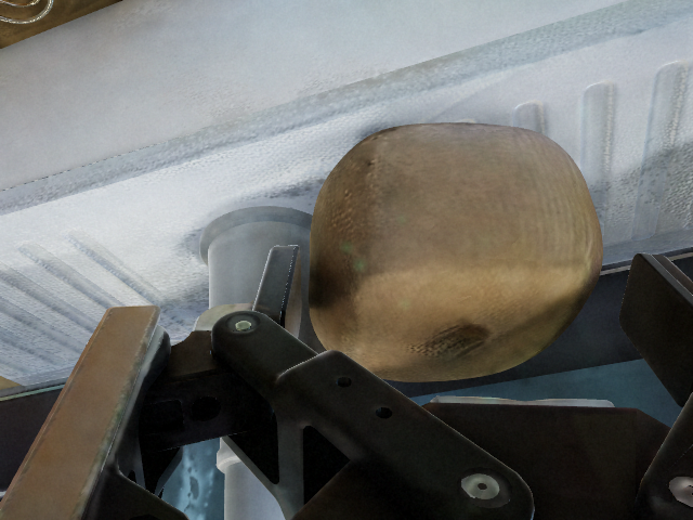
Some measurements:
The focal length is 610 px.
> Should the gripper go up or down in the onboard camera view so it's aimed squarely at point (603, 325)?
down
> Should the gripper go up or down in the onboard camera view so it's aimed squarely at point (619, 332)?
down
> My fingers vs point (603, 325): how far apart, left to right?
right by 2.6 inches
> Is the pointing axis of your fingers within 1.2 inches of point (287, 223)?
no
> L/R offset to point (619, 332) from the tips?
right by 2.8 inches
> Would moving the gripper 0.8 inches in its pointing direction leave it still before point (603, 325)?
yes
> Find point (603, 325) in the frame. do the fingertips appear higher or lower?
higher
